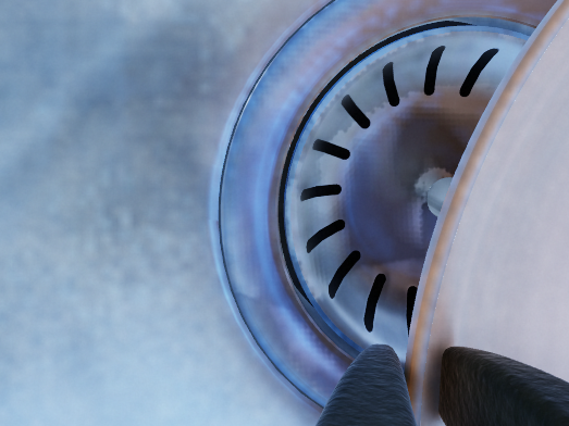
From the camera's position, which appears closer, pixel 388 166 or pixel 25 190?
pixel 25 190

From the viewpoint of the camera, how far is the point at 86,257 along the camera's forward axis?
0.189 metres

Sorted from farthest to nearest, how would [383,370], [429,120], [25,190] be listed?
[429,120]
[25,190]
[383,370]

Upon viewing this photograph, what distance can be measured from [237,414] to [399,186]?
0.069 metres

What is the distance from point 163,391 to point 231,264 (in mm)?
33

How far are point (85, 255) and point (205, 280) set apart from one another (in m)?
0.027

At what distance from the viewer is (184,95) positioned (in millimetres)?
186

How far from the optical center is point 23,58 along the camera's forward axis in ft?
0.579

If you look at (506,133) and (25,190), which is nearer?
(506,133)

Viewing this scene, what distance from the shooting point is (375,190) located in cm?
22.1

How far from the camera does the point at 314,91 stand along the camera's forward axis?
19.3 cm

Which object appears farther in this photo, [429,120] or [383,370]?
[429,120]

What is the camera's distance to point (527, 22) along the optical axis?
0.198 meters

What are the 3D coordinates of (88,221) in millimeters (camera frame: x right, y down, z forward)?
(-43, 2, 188)

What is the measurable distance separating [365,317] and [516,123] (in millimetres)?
85

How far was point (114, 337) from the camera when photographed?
19.4 cm

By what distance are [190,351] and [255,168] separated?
44mm

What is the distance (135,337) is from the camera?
195 mm

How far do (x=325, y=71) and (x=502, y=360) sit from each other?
0.081 meters

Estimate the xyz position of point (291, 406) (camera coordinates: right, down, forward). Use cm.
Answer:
(0.1, 4.5, 20.6)

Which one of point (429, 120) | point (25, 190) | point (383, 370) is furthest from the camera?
point (429, 120)

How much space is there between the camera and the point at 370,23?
0.191 meters

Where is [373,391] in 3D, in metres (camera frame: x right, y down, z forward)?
(0.012, 0.024, 0.119)
